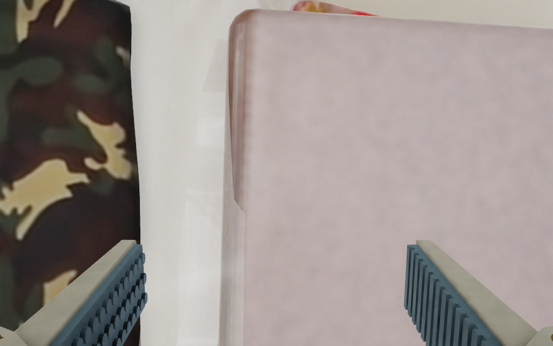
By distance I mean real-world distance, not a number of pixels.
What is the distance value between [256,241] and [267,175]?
3.0 centimetres

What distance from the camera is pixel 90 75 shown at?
255 mm

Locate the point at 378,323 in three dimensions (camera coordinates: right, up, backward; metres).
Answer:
(0.047, -0.070, -0.222)

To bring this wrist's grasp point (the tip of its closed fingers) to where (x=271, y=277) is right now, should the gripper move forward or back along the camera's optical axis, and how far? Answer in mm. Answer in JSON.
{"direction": "forward", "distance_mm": 67}

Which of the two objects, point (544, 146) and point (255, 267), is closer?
point (255, 267)

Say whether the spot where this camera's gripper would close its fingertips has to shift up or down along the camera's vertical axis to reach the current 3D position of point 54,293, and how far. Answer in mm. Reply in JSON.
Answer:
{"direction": "down", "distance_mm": 34}

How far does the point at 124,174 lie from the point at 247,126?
0.081 meters

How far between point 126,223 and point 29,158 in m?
0.059

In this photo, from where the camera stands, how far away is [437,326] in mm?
111

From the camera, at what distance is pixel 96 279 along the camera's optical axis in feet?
0.361

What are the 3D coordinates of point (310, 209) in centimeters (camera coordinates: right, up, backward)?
(1.6, -1.7, -22.1)

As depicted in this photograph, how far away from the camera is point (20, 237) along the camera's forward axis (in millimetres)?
241

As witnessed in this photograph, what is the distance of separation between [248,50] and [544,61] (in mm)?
149

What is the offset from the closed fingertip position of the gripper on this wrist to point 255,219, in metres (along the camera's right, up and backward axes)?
(-0.009, 0.006, -0.067)

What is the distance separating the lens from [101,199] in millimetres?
250

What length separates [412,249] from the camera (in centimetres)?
13.3

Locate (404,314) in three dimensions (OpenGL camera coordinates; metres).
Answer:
(0.060, -0.066, -0.224)

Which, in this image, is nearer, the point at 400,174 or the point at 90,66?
the point at 400,174

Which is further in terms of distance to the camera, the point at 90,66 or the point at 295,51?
the point at 90,66

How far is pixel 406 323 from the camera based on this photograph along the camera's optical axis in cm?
22.4

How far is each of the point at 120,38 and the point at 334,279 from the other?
0.566 feet

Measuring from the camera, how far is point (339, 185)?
0.223 metres

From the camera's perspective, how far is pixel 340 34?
0.744 feet

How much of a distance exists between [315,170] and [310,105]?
0.099 ft

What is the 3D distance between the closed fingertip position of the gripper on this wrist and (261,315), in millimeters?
75
